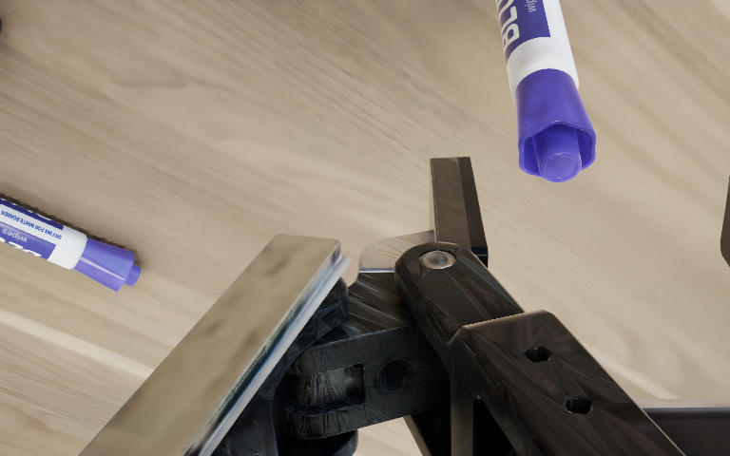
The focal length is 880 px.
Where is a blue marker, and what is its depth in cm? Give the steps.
Location: (528, 28)
Edges: (503, 52), (568, 37)
Apparent span = √((568 - 503)² + (52 - 37)²) = 67 px
True span ≈ 1.7 cm
Depth = focal length × true span / apparent span = 880 × 1.7 / 67 = 22.3 cm
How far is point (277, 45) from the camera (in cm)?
32.7
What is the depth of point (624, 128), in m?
0.35
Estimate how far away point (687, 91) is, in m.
0.34
